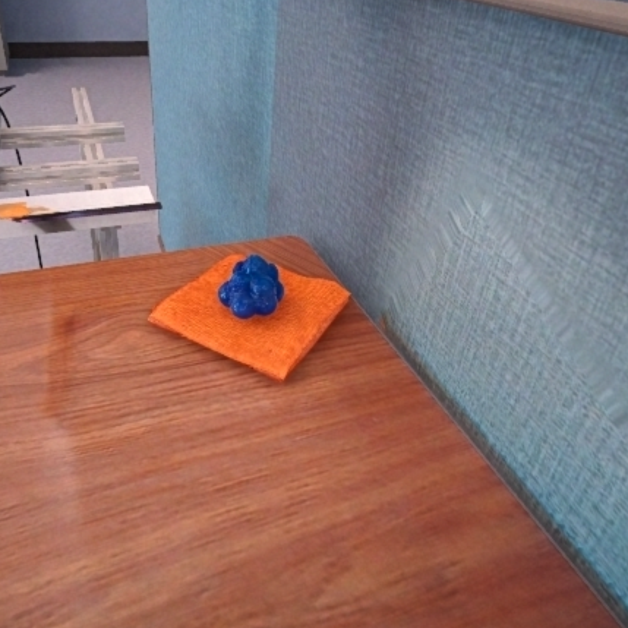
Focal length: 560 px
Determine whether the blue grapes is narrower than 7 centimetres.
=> yes
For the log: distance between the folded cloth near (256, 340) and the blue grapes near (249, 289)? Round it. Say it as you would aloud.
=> four centimetres
